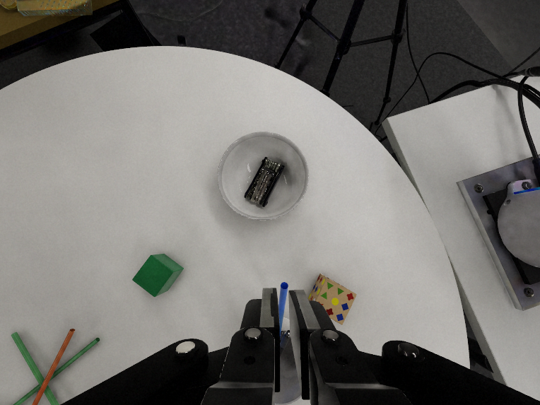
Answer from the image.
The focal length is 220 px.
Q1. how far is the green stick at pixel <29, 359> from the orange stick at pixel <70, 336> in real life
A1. Approximately 0.088 m.

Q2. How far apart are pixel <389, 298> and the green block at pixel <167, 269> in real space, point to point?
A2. It's about 0.399 m.

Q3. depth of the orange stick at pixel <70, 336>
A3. Looks like 0.376 m.

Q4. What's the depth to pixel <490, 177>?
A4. 0.442 m, roughly.

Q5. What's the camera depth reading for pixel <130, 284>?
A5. The depth is 0.416 m.

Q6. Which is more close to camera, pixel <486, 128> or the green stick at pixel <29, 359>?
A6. The green stick at pixel <29, 359>, by the look of it.

